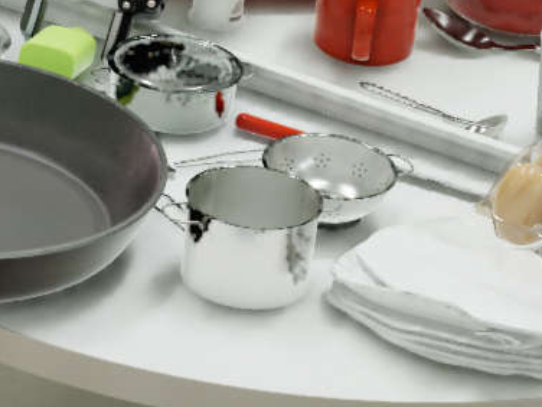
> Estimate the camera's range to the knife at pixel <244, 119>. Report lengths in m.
around 3.14 metres
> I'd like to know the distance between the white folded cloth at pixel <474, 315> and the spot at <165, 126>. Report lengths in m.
around 0.37 metres
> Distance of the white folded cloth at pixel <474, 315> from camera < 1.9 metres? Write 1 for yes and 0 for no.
0
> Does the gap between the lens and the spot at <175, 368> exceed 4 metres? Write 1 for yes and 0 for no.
0
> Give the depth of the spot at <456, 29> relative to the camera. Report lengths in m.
around 3.33 metres
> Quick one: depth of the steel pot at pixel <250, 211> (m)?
around 2.97 metres
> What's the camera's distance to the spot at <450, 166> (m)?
around 3.14 metres
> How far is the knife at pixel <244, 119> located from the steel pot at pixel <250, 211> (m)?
around 0.18 metres
